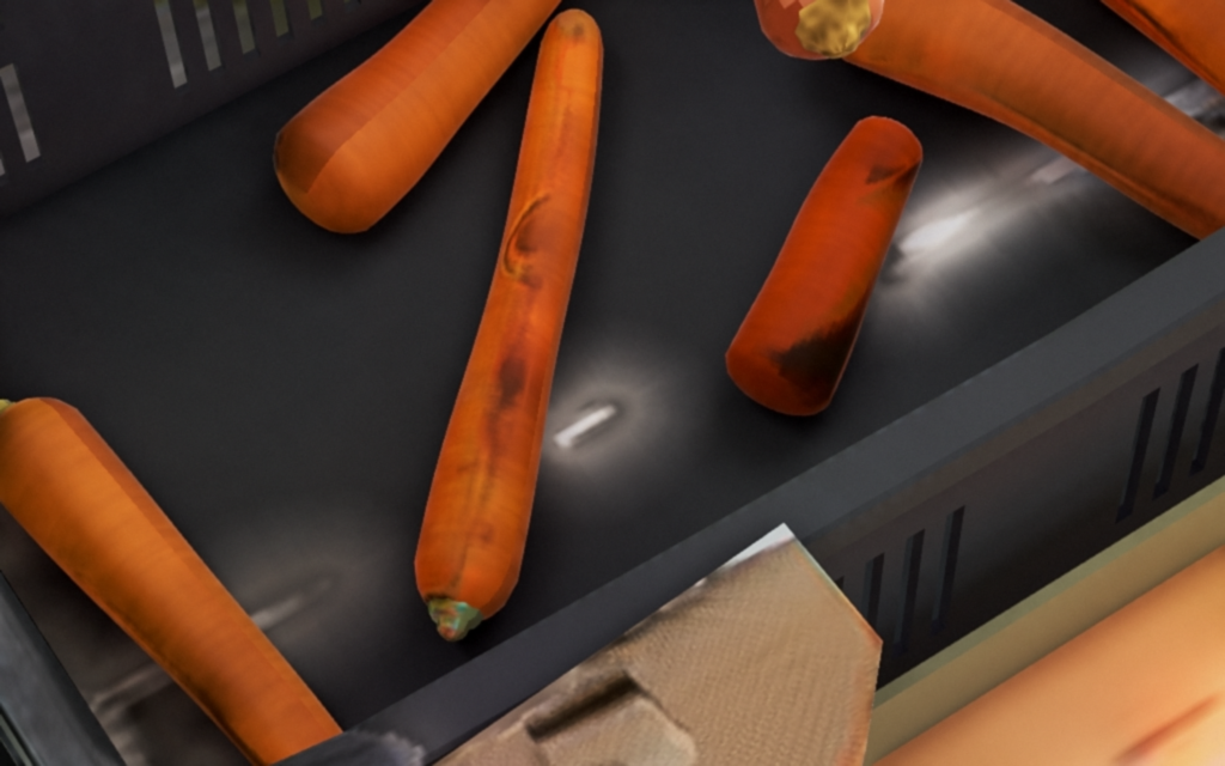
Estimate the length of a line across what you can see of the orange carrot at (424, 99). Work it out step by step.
Actual size ≈ 3.8 cm
Edges: (377, 52), (456, 131)
Size in the image = √((456 - 377)² + (131 - 52)²) = 112 px
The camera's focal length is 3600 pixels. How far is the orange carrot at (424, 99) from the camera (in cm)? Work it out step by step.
Distance = focal length × actual size / size in the image = 3600 × 3.8 / 112 = 122.1 cm
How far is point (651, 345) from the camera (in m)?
1.211
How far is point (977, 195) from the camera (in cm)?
124.0
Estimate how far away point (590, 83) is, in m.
1.231
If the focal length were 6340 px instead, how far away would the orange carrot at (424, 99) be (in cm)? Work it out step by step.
Distance = focal length × actual size / size in the image = 6340 × 3.8 / 112 = 215.1 cm
